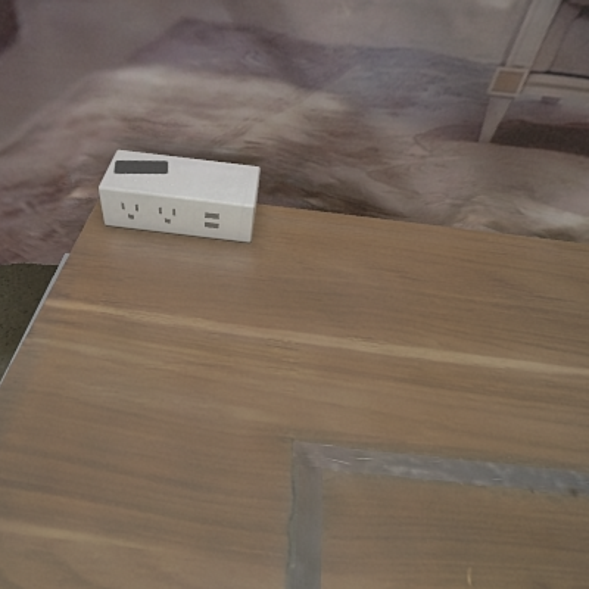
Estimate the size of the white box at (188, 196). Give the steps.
True size ≈ 14.0 cm
Edge pixels: (99, 186), (256, 205)
Size in pixels = √((256 − 99)² + (205 − 186)²) = 158 px
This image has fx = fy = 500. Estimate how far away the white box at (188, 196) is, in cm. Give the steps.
Distance from the camera = focal length × true size ÷ size in pixels = 500 × 14.0 ÷ 158 = 44.3 cm
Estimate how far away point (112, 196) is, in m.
0.45
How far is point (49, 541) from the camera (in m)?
0.29
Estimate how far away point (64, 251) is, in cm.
62.7
